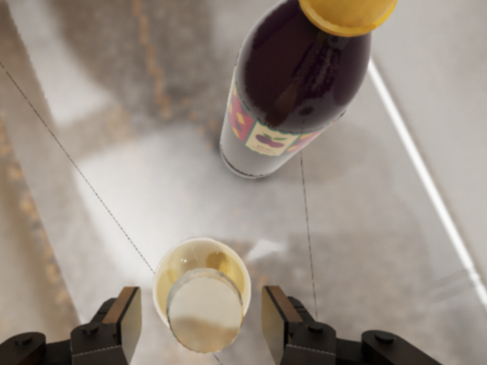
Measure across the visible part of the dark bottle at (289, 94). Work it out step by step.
True size ~ 5.6 cm
Opposite edges: (235, 64), (336, 120)
Apparent size = sqrt((336 - 235)**2 + (120 - 64)**2) = 115 px
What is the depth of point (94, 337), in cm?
10.3
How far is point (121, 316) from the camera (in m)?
0.119
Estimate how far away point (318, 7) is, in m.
0.109
